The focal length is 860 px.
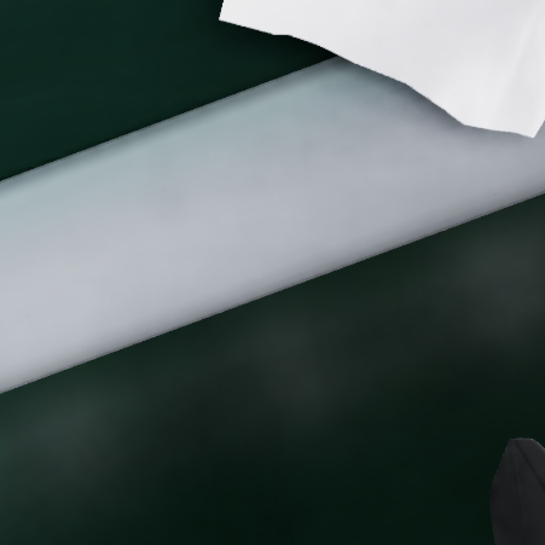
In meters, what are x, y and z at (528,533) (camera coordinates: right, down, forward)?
(0.031, 0.032, 0.110)

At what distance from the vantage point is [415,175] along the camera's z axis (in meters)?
0.187

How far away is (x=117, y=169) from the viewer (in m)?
0.182

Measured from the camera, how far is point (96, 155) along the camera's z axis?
0.181 m

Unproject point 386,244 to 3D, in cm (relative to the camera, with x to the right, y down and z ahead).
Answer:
(2.4, -0.6, 18.7)

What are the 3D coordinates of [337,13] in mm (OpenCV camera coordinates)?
(13, -52, 175)

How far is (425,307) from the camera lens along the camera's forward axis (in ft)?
0.621

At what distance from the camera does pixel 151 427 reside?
0.608 ft

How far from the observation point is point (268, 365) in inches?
7.36

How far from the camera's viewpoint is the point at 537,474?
108mm

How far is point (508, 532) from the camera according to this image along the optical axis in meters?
0.117

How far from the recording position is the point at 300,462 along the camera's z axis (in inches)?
7.41
